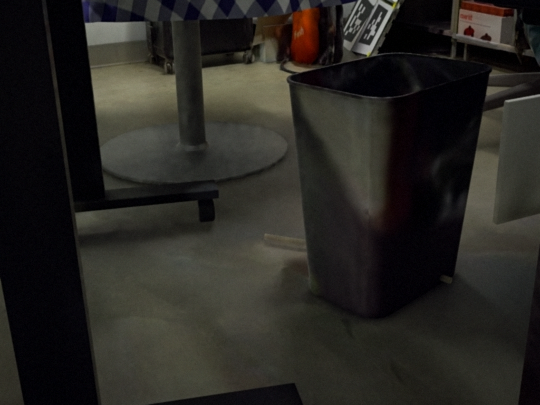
Q: Estimate the waste bin's real width, not how big it looks in the image.
A: Just about 31.6 cm.
Q: Length of the waste bin?
A: It measures roughly 48.1 cm.
